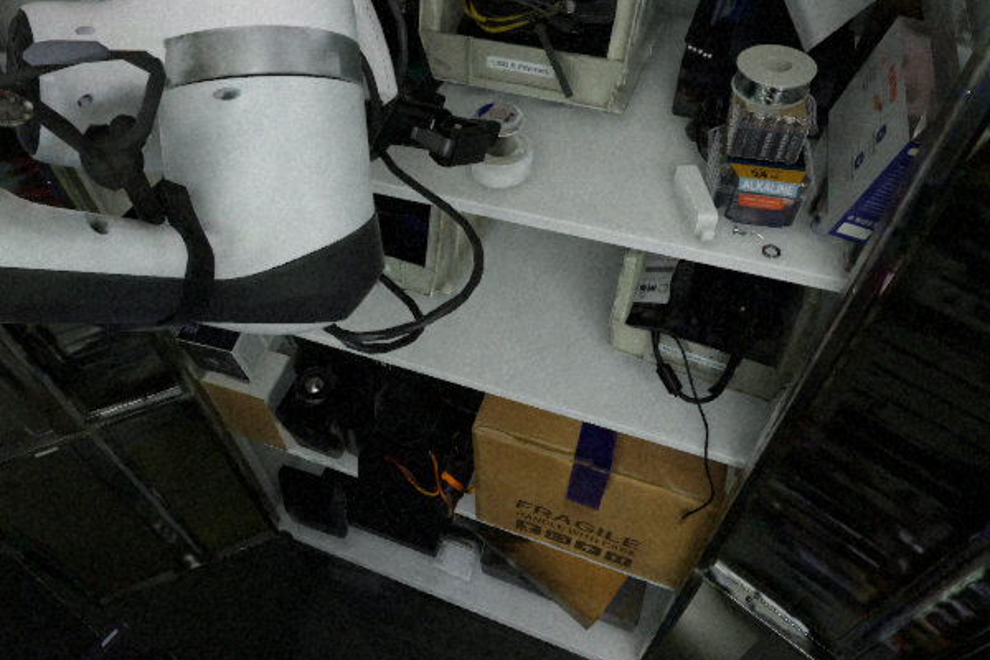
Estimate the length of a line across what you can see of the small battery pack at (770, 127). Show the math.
Physical span ≈ 7.1 cm
Edge pixels: (726, 127), (816, 129)
Span in the image = sqrt((816 - 726)^2 + (129 - 127)^2) = 90 px
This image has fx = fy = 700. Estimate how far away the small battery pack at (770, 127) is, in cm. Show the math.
Depth = focal length * physical span / span in the image = 700 * 7.1 / 90 = 55.2 cm
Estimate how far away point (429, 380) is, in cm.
112.1
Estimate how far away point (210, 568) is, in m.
1.81
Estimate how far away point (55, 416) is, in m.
1.11
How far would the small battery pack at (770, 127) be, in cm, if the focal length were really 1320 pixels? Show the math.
Depth = focal length * physical span / span in the image = 1320 * 7.1 / 90 = 104.1 cm
